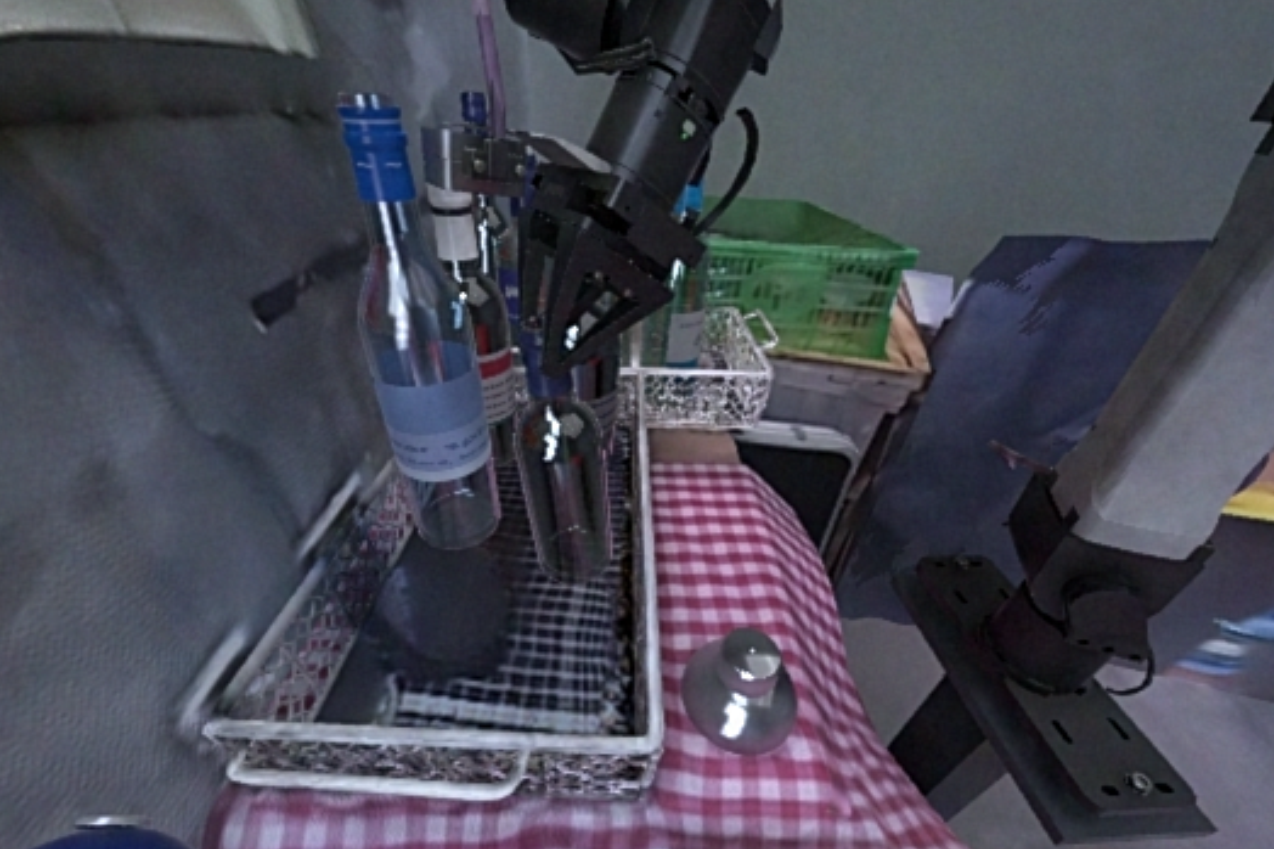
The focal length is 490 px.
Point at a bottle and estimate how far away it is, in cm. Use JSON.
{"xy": [572, 546], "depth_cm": 35.0}
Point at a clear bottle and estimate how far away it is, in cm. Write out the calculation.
Pixel: (431, 370)
Edge pixels: (357, 92), (470, 547)
Span in pixels = sqrt((470 - 357)^2 + (547 - 92)^2) = 469 px
Physical span ≈ 31.2 cm
Depth = focal length * physical span / span in pixels = 490 * 31.2 / 469 = 32.6 cm
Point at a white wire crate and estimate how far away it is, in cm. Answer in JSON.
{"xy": [572, 711], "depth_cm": 32.3}
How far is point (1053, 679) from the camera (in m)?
0.340
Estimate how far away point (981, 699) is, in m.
0.376
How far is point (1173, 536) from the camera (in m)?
0.259
